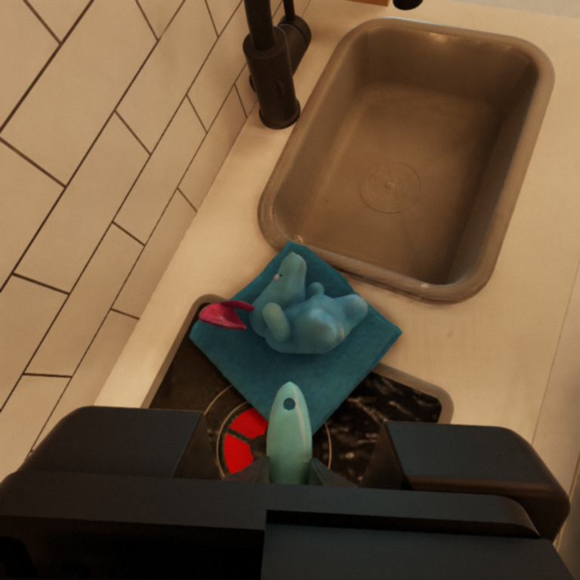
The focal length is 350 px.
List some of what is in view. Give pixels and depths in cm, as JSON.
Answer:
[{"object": "tap lever", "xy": [288, 18], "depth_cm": 26.4}, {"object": "blue plush toy", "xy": [309, 320], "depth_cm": 19.2}]

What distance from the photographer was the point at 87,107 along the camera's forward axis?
17.2 cm

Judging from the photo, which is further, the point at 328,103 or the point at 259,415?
the point at 328,103

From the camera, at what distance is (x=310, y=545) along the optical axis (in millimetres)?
34

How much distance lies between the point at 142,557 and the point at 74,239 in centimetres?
19.3

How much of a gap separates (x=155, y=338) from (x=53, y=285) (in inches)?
3.51

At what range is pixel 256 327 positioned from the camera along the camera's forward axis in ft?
0.72

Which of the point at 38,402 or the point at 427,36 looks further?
the point at 427,36

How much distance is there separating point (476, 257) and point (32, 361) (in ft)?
0.94

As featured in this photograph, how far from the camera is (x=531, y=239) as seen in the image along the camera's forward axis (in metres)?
0.24

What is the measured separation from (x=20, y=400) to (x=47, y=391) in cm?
1.7

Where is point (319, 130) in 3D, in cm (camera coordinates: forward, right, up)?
(31.4, 2.6, 14.5)

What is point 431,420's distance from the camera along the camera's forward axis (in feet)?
0.71

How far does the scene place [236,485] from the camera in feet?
0.12

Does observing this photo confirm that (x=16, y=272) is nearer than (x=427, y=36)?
Yes

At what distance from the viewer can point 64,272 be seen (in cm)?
19.4

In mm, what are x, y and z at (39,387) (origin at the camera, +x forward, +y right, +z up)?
(206, -149, -58)

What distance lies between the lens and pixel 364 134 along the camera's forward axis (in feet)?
1.20
